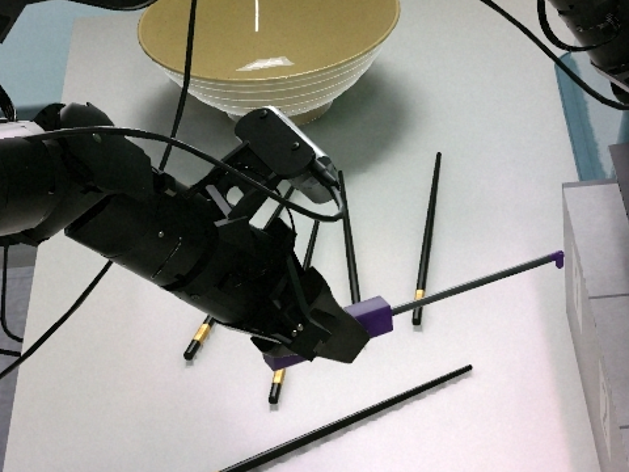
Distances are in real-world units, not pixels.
The spot at pixel <338, 352> and the spot at pixel <156, 317> are 32 cm apart.
Between the spot at pixel <203, 20> and the chopstick at <186, 354>, the one that lies farther from the camera is the spot at pixel <203, 20>.
Looking at the spot at pixel <156, 317> and the spot at pixel <527, 50>, the camera sits closer to the spot at pixel <156, 317>.
The camera is separated from the spot at pixel <338, 352> by 124 cm.
